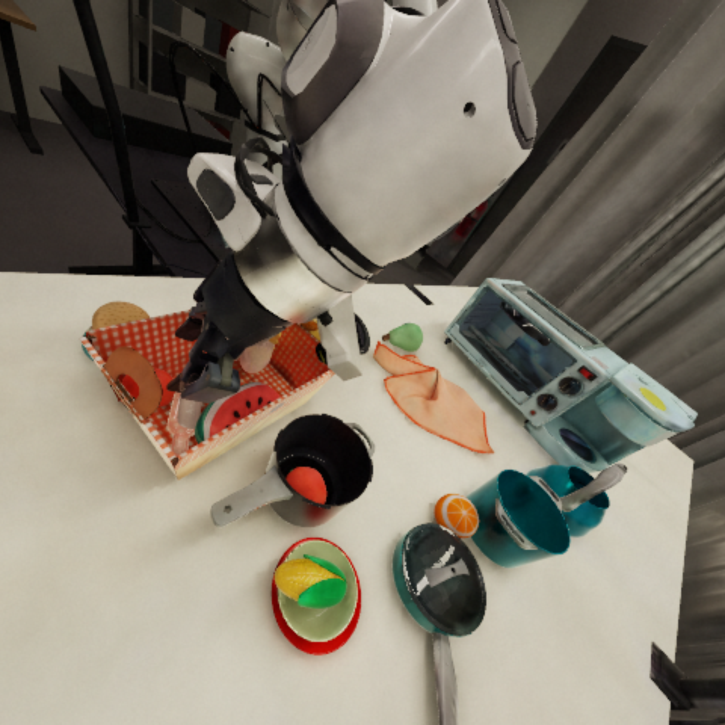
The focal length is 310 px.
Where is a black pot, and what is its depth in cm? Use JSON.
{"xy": [327, 449], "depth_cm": 43.1}
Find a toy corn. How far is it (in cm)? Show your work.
Position in the image: (311, 573)
Edges: (275, 574), (345, 589)
Span in pixels = √((345 − 275)² + (589 − 574)²) = 72 px
Physical span ≈ 7.1 cm
Depth = focal length × physical span / span in pixels = 310 × 7.1 / 72 = 30.6 cm
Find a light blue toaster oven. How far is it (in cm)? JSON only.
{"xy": [617, 413], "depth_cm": 57.5}
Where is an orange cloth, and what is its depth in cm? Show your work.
Position in the image: (417, 397)
Edges: (373, 356), (490, 446)
Span in pixels = √((490 − 373)² + (446 − 356)²) = 148 px
Physical span ≈ 29.4 cm
Depth = focal length × physical span / span in pixels = 310 × 29.4 / 148 = 61.6 cm
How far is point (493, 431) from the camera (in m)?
0.661
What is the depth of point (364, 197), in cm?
15.3
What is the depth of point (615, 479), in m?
0.476
